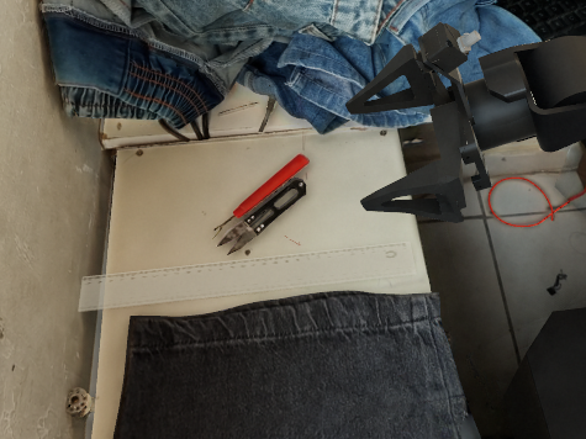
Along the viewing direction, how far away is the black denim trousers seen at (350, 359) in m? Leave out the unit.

0.598

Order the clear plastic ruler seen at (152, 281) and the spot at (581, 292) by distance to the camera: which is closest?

clear plastic ruler seen at (152, 281)

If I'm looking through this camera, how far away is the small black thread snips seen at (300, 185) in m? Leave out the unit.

0.690

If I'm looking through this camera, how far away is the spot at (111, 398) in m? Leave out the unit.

0.602

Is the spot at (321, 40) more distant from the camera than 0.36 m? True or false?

True

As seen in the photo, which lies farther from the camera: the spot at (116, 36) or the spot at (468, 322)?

spot at (468, 322)

